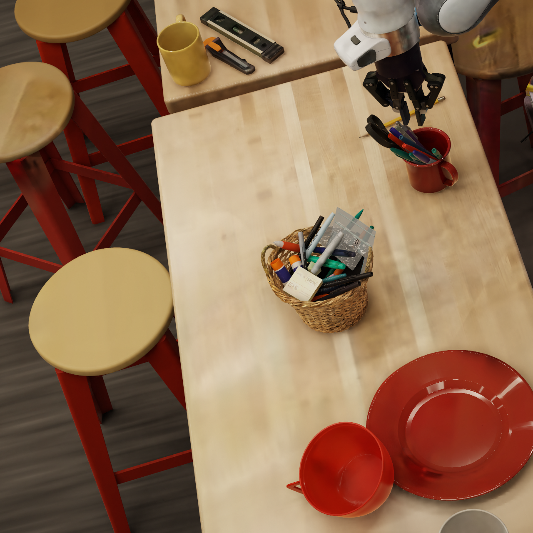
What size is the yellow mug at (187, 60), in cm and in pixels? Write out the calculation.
Physical size ≈ 12.8 cm
Edges: (172, 23), (197, 84)
Size in pixels = √((197 − 172)² + (84 − 23)²) = 66 px
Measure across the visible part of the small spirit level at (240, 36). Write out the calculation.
Physical size ≈ 4.3 cm
Edges: (236, 43), (247, 25)
Size in pixels = √((247 − 236)² + (43 − 25)²) = 21 px
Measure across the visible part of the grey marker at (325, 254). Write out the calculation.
Physical size ≈ 8.3 cm
Edges: (312, 272), (343, 232)
Size in pixels = √((343 − 312)² + (272 − 232)²) = 51 px
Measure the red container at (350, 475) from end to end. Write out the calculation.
Physical size ≈ 14.3 cm
Edges: (308, 444), (385, 501)
Size in pixels = √((385 − 308)² + (501 − 444)²) = 96 px
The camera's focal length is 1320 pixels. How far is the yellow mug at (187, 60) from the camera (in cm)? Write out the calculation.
Depth = focal length × physical size / size in pixels = 1320 × 12.8 / 66 = 256.0 cm
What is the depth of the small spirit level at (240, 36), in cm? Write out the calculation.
Depth = focal length × physical size / size in pixels = 1320 × 4.3 / 21 = 270.3 cm
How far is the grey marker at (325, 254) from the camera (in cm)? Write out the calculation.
Depth = focal length × physical size / size in pixels = 1320 × 8.3 / 51 = 214.8 cm
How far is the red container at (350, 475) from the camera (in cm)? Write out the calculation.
Depth = focal length × physical size / size in pixels = 1320 × 14.3 / 96 = 196.6 cm
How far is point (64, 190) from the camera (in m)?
3.776
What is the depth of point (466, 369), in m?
2.073
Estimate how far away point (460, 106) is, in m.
2.445
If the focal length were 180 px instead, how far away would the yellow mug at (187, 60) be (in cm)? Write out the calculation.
Depth = focal length × physical size / size in pixels = 180 × 12.8 / 66 = 34.9 cm
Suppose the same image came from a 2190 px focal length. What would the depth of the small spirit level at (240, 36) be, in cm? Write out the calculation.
Depth = focal length × physical size / size in pixels = 2190 × 4.3 / 21 = 448.4 cm
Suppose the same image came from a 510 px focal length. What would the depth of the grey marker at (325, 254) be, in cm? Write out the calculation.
Depth = focal length × physical size / size in pixels = 510 × 8.3 / 51 = 83.0 cm
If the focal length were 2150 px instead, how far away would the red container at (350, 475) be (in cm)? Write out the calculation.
Depth = focal length × physical size / size in pixels = 2150 × 14.3 / 96 = 320.3 cm
